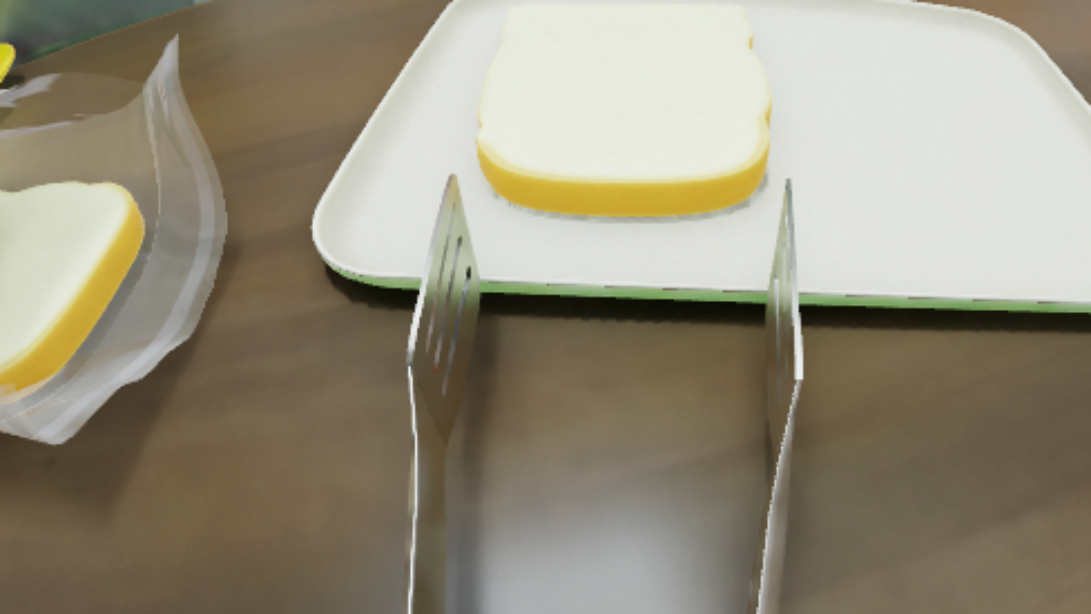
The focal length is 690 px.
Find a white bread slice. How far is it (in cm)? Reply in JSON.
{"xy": [668, 68], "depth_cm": 25.5}
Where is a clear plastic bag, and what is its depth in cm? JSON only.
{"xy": [16, 146], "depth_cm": 22.8}
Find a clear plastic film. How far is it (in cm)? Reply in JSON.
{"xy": [179, 307], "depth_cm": 18.3}
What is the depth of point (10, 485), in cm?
13.7
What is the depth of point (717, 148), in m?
0.216
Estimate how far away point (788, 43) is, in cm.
30.5
